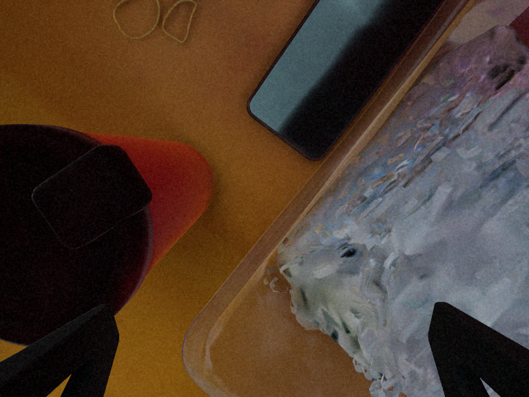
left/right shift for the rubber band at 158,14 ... left 9.1 cm
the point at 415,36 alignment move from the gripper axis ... right 10.6 cm, then up 6.8 cm
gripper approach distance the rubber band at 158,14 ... 23.8 cm
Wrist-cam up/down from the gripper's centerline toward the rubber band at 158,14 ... up
